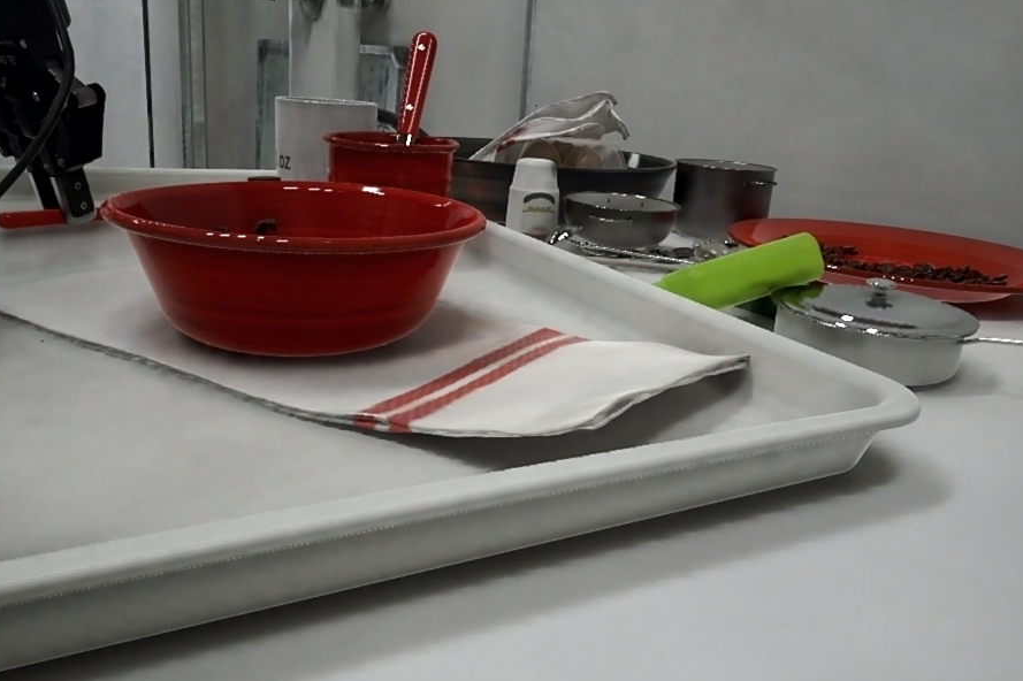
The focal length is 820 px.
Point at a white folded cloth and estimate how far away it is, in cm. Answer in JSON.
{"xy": [455, 379], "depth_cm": 32.7}
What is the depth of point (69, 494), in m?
0.233
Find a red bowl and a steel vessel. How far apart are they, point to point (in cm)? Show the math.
Red bowl: pixel (407, 240), depth ≈ 31.6 cm
Steel vessel: pixel (603, 228), depth ≈ 62.5 cm
Difference in the image plane ≈ 10.4 cm
Depth difference = 62.5 − 31.6 = 30.9 cm
Distance = √(difference in the image plane² + depth difference²) = √(10.4² + 30.9²) = 32.6 cm
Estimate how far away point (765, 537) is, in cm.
25.0
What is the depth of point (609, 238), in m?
0.630
